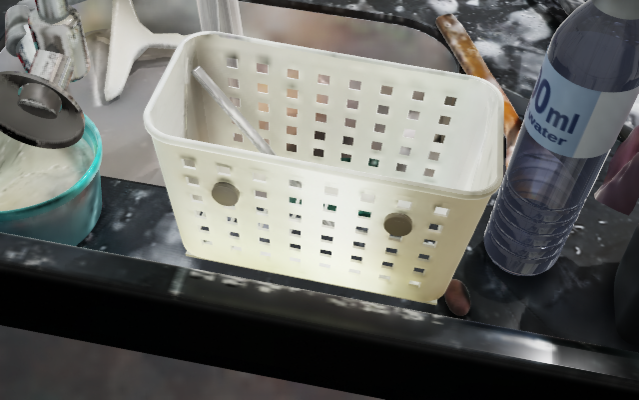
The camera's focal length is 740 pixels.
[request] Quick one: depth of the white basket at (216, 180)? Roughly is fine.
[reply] The white basket at (216, 180) sits about 36 cm away.
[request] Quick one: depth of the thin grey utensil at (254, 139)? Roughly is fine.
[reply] The thin grey utensil at (254, 139) sits about 40 cm away.
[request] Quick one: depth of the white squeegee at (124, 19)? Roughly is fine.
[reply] The white squeegee at (124, 19) sits about 74 cm away.
